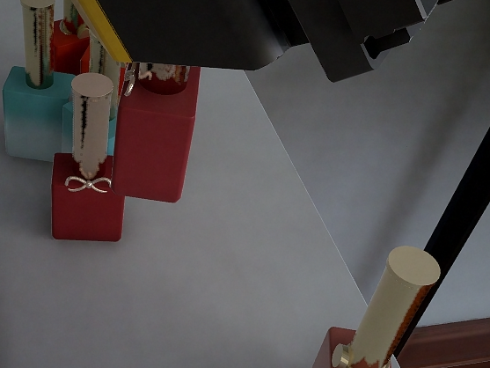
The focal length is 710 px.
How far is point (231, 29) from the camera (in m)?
0.142
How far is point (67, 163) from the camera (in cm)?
30.0
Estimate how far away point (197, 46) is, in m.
0.149
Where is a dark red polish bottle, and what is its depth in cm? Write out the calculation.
Pixel: (153, 131)
Opposite edges: (116, 127), (192, 135)
Size in the image = √((192 − 116)² + (135 − 127)²) = 76 px
Real size ≈ 2.1 cm
Distance from the camera = focal length × real size / size in the image = 710 × 2.1 / 76 = 19.6 cm
